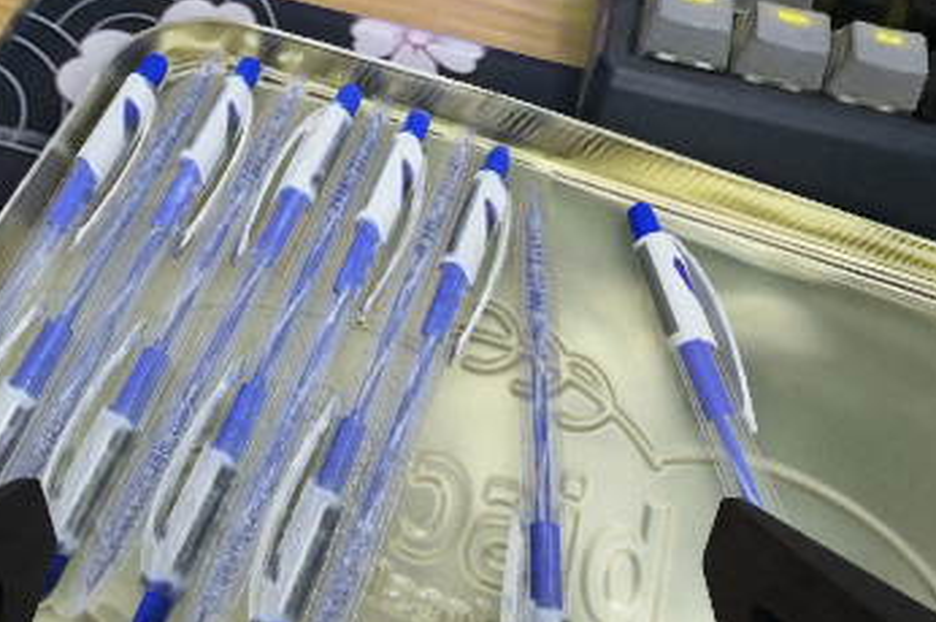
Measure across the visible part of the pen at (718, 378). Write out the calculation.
True size ≈ 1.4 cm
Opposite edges: (687, 390), (743, 369)
Size in the image = √((743 − 687)² + (390 − 369)²) = 60 px
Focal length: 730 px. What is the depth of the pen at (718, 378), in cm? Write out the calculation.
Distance = focal length × true size ÷ size in the image = 730 × 1.4 ÷ 60 = 17.0 cm
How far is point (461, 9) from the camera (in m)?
0.222
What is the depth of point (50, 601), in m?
0.150
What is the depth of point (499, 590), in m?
0.153
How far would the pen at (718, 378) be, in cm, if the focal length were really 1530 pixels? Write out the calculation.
Distance = focal length × true size ÷ size in the image = 1530 × 1.4 ÷ 60 = 35.7 cm
